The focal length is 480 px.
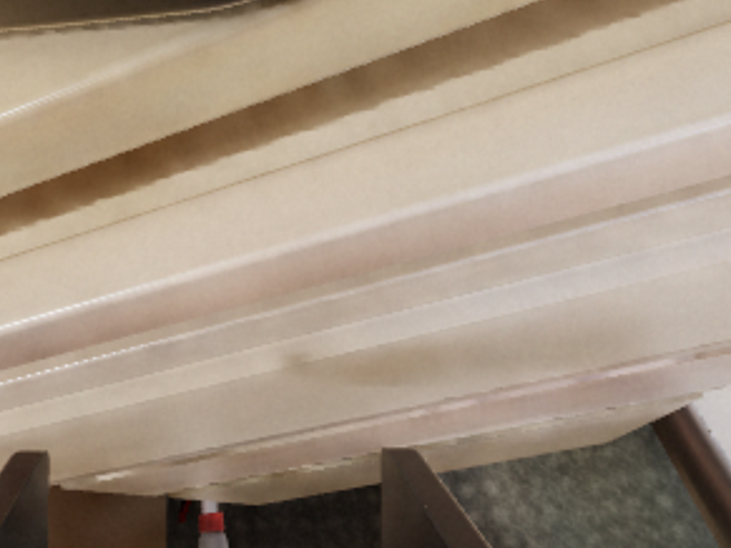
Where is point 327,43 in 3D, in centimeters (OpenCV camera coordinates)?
(-0.7, -3.7, 7.2)

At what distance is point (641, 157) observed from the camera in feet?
0.312

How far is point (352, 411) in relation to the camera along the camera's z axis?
23.6 centimetres

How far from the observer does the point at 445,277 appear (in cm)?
12.0

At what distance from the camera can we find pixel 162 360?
0.123 m

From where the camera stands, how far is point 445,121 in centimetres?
9.7

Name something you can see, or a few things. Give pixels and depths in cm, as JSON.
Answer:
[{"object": "drawer", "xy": [729, 360], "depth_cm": 31.1}]

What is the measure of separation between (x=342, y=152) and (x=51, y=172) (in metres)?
0.058

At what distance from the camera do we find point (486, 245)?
4.59 inches

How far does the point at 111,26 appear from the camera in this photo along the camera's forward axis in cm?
6.5

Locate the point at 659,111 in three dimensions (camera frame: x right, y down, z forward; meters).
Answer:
(0.043, -0.030, 0.094)

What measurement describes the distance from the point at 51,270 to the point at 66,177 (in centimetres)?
2.8

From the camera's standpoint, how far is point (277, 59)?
71 mm

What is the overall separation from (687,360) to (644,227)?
7.41 inches
